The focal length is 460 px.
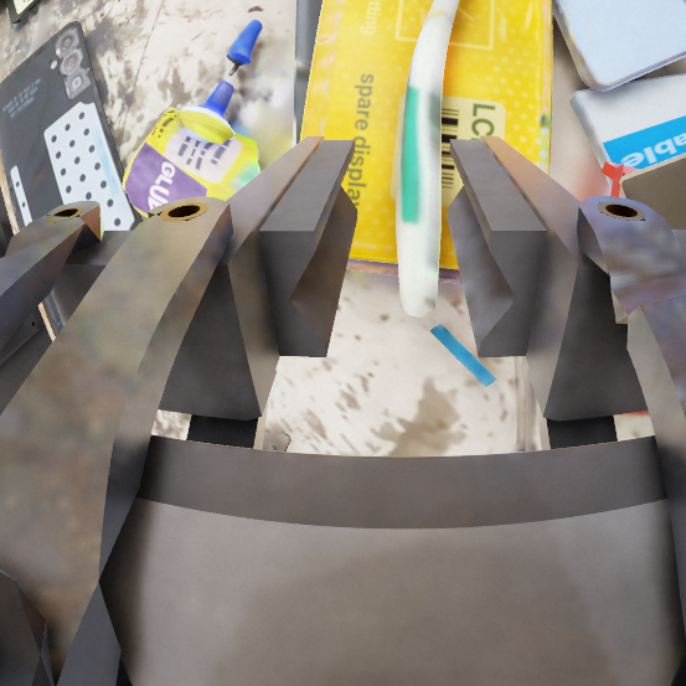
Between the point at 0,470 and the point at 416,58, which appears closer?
the point at 0,470

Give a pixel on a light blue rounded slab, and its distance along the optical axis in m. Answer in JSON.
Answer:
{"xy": [620, 24], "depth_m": 0.125}

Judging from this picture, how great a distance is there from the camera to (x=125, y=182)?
16.3 cm

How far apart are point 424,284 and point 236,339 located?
0.289 ft

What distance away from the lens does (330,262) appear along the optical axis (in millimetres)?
83

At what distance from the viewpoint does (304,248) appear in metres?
0.060

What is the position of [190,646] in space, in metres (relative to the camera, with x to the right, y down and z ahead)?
(-0.007, 0.015, 0.018)

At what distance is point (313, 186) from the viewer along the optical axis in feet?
0.239

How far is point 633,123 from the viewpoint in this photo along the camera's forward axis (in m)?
0.142

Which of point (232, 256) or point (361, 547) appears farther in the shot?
point (232, 256)

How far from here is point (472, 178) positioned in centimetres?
7.3

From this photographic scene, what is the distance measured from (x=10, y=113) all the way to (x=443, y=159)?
0.232 m

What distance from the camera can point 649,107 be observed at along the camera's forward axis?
0.140 m

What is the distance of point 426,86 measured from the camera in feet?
0.398

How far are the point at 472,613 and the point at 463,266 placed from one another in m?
0.073

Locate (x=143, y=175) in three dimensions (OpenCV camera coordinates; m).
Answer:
(-0.080, -0.061, 0.160)

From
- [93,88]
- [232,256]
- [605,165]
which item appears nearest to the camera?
[232,256]
